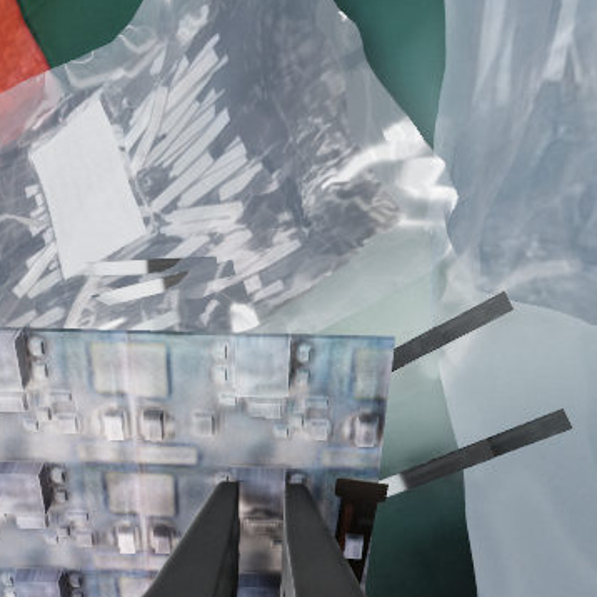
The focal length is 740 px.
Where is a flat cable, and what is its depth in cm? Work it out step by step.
Location: (477, 319)
Opposite edges: (442, 334), (509, 300)
Span in the image = √((509 - 442)² + (334 - 300)²) = 75 px
Actual span ≈ 2.3 cm
Depth = focal length × actual span / span in the image = 740 × 2.3 / 75 = 22.7 cm
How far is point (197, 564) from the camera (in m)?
0.08
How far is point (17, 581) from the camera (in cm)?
12.0
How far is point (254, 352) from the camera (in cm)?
9.7
